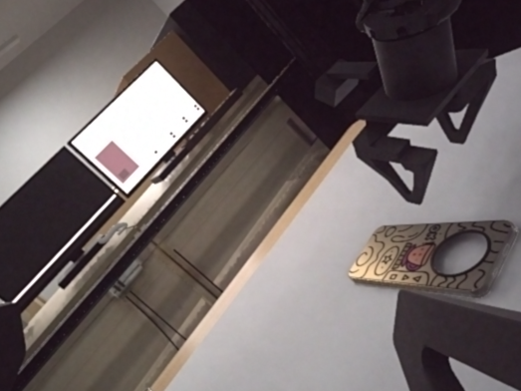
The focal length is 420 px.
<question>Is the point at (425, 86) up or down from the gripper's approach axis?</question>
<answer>up</answer>
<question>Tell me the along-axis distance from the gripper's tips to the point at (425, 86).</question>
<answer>26.0 centimeters</answer>
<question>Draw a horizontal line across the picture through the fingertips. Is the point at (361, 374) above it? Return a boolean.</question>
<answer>false</answer>
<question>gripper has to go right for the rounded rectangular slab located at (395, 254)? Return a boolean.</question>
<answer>true</answer>
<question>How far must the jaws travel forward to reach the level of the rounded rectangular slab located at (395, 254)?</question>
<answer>32.5 centimeters</answer>
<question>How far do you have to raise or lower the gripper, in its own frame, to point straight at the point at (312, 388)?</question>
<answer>down 23.5 centimeters</answer>
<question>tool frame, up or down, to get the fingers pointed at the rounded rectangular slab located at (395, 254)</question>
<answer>down</answer>
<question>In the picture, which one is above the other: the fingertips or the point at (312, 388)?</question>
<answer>the fingertips</answer>
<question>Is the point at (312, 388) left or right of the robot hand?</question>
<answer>right</answer>
